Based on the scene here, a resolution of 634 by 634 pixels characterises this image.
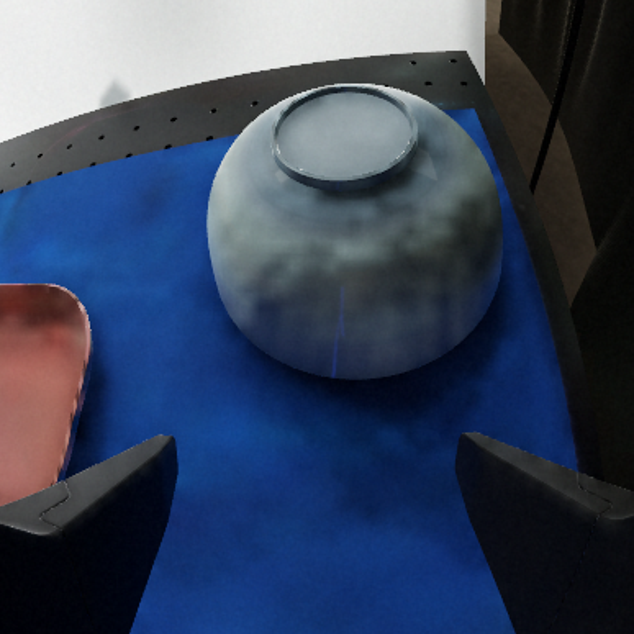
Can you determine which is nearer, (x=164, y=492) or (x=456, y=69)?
(x=164, y=492)

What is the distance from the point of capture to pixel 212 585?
17.2 cm

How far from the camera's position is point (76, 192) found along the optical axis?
290mm

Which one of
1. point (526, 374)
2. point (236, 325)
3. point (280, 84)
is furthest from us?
point (280, 84)

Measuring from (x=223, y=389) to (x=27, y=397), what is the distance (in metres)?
0.114

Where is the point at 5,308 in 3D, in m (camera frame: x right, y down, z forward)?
(-0.184, -0.006, 0.241)

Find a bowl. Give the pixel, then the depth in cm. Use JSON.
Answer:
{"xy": [374, 190], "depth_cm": 16.4}

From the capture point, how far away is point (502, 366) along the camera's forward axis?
0.200 metres

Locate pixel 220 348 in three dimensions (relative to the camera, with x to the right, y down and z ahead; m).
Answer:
(-0.046, 0.015, 0.222)

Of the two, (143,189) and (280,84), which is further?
(280,84)

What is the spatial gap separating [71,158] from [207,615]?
0.318 metres

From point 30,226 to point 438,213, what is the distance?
267 mm

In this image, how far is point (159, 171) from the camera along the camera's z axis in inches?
11.21

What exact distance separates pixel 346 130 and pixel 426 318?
0.257ft

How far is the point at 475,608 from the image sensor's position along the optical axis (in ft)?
0.515

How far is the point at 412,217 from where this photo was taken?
0.164 m

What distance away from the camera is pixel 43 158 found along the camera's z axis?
0.320 m

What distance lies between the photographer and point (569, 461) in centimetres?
17.7
